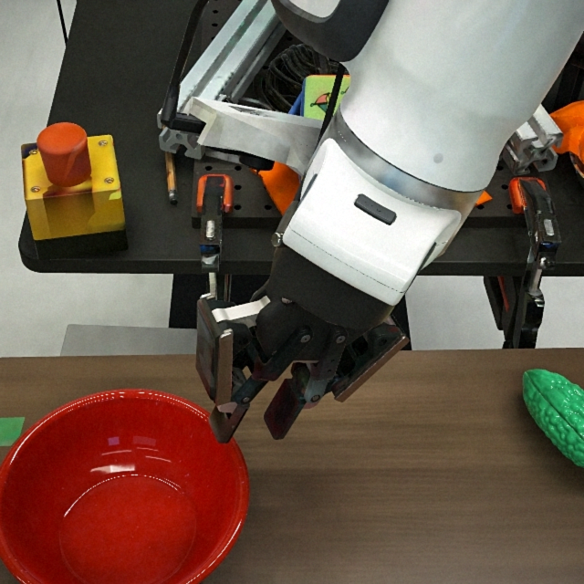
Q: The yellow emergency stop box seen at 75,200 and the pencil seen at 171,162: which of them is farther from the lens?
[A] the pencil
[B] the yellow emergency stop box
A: A
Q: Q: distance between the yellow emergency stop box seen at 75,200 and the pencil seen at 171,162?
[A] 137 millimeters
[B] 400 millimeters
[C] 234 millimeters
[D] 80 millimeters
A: A
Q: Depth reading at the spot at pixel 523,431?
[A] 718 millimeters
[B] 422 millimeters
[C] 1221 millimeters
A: A
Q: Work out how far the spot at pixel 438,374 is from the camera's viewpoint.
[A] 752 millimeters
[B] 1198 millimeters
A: A
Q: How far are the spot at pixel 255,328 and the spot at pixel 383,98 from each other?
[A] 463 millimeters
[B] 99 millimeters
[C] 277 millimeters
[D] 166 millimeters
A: D
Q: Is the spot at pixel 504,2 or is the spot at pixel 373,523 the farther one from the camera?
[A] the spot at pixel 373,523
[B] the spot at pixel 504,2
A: A
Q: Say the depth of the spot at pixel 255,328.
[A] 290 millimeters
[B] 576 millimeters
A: B
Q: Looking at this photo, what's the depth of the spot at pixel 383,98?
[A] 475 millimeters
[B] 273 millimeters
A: A
